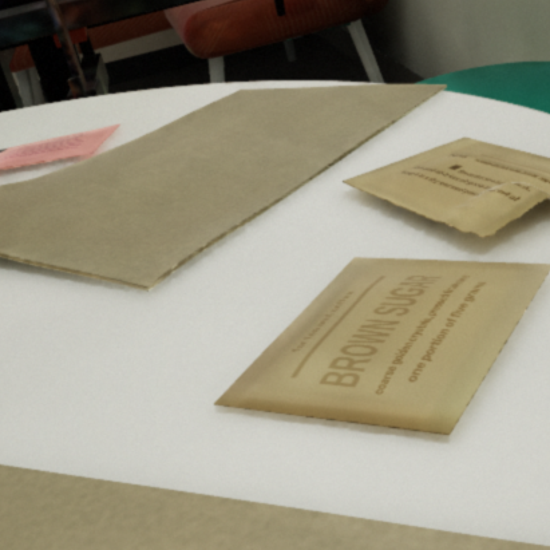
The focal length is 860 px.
- distance the small tan sugar sachet near (x=398, y=370) to the brown paper near (x=146, y=190): 15.3 cm
- the pink rectangular packet near (x=79, y=147) depth: 36.8 cm
- pixel (x=321, y=522) / the pink rectangular packet near (x=79, y=147) distance: 26.9 cm
- closest between the small tan sugar sachet near (x=398, y=370) and the brown paper near (x=146, y=190): the small tan sugar sachet
